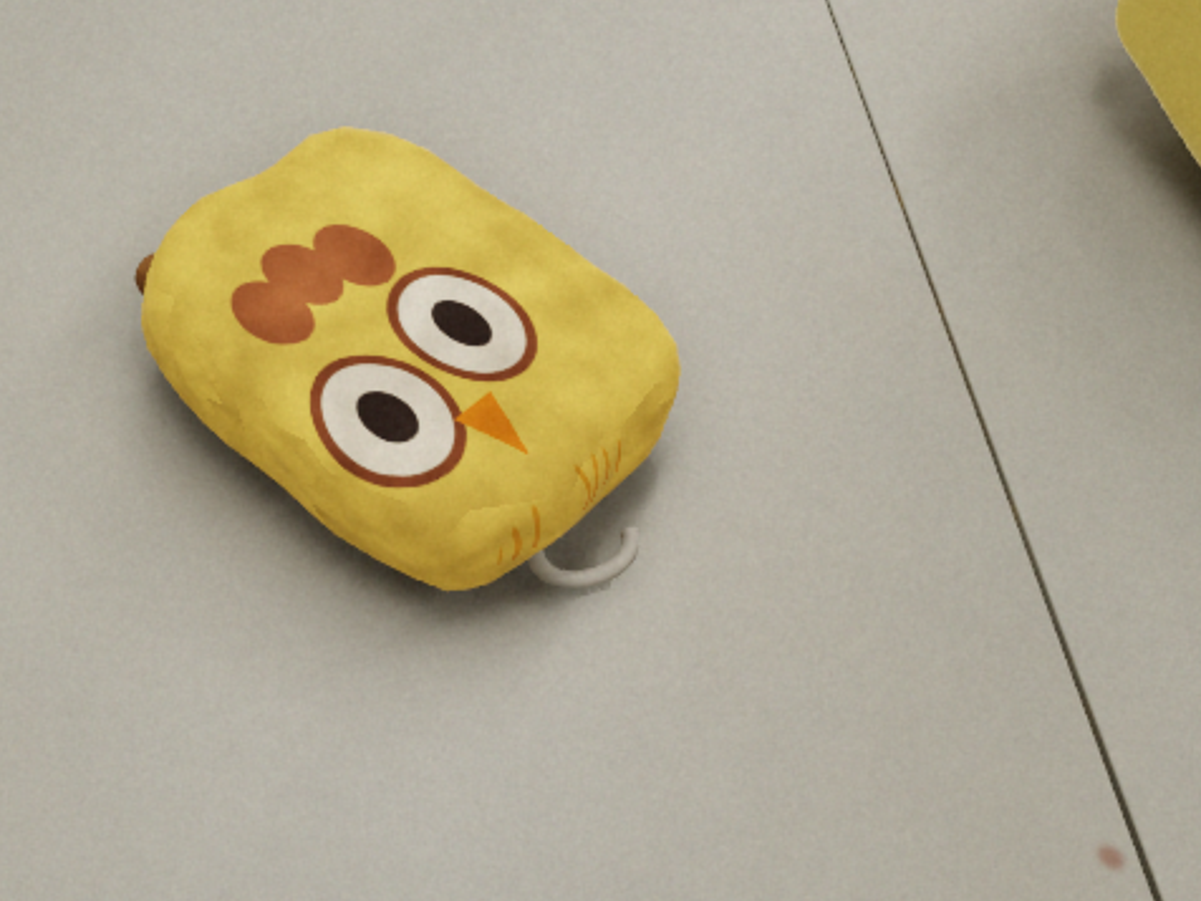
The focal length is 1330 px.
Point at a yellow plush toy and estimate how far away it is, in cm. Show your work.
Position in the image: (480, 379)
Opposite edges: (194, 203), (602, 498)
Span in the image = sqrt((602 - 194)^2 + (498 - 203)^2) = 503 px
True span: about 10.4 cm
Depth = focal length * true span / span in the image = 1330 * 10.4 / 503 = 27.5 cm
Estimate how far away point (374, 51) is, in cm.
35.7
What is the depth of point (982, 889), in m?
0.25
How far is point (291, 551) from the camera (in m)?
0.28
